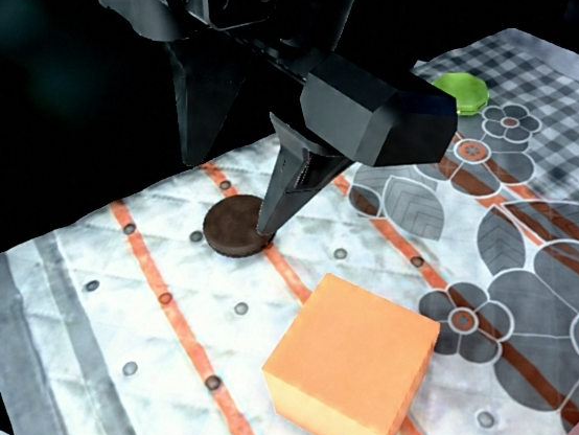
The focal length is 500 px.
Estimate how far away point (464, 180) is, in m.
0.353
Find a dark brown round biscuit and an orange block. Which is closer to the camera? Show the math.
Dark brown round biscuit: pixel (236, 220), depth ≈ 32.1 cm
Orange block: pixel (343, 348), depth ≈ 21.6 cm
Compare the depths: 21.6 < 32.1
Answer: orange block
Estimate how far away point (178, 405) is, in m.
0.262
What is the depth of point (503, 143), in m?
0.376
